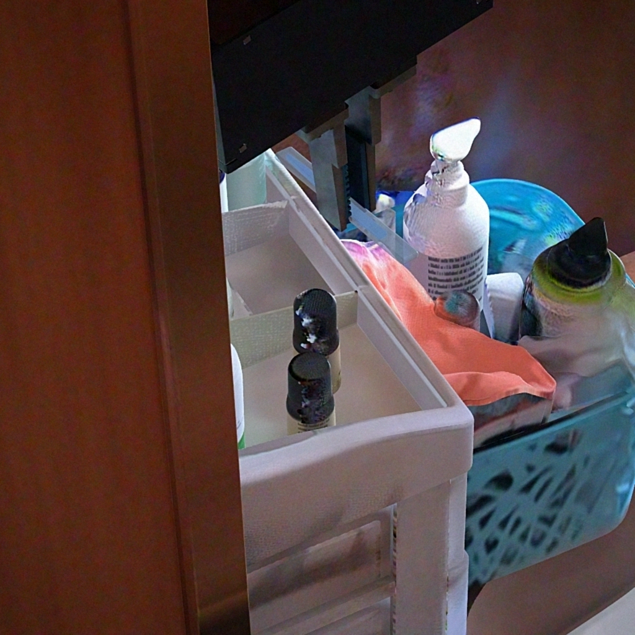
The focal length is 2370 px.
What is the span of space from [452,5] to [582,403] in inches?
12.48

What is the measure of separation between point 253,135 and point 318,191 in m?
0.111

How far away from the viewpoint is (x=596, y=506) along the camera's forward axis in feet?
4.547

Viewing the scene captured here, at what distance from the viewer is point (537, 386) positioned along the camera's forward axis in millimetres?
1281

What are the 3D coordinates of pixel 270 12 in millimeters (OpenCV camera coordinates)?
(-20, -129, 1001)

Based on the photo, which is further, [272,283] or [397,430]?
[272,283]

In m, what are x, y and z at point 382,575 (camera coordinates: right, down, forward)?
(0.033, 0.131, 1.199)

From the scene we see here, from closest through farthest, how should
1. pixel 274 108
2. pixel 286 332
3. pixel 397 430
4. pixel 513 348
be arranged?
pixel 274 108, pixel 397 430, pixel 286 332, pixel 513 348

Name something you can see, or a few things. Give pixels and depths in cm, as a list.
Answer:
- small jar (464,301): 135.1 cm

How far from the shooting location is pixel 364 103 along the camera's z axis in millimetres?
1099

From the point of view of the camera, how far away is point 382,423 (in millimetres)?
1110

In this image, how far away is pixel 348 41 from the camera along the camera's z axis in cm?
104.4

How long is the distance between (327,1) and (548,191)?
432 mm

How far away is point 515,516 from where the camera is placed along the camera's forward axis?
4.433ft

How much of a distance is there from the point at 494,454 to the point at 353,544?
0.152 meters

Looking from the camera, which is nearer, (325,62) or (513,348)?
(325,62)

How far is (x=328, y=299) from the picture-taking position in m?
1.141

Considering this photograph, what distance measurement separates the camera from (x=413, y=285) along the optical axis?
1.362 m
